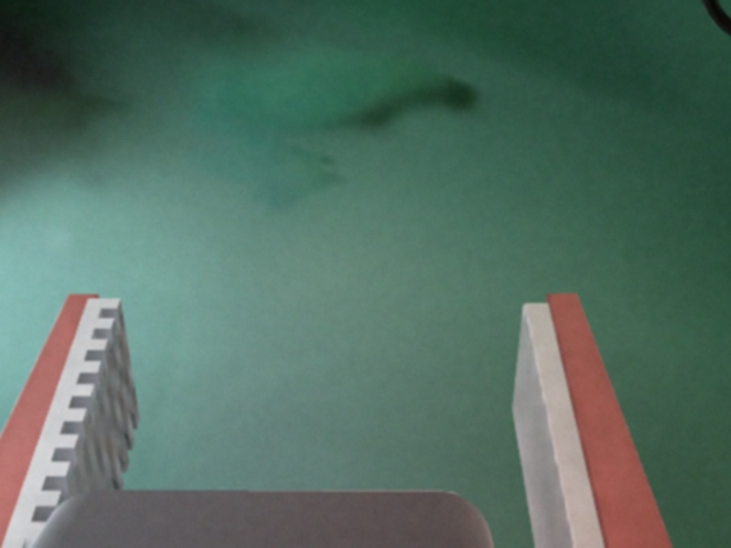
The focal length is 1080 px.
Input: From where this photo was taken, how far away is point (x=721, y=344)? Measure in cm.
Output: The camera is 103.9 cm from point (x=721, y=344).
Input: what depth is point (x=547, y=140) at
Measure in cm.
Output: Close to 108.0 cm.
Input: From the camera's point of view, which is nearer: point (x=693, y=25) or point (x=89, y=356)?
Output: Point (x=89, y=356) is the nearer one.
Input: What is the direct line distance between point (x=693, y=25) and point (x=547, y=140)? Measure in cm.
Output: I'd say 19.7 cm.
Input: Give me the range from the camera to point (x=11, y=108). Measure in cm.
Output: 108.6 cm.
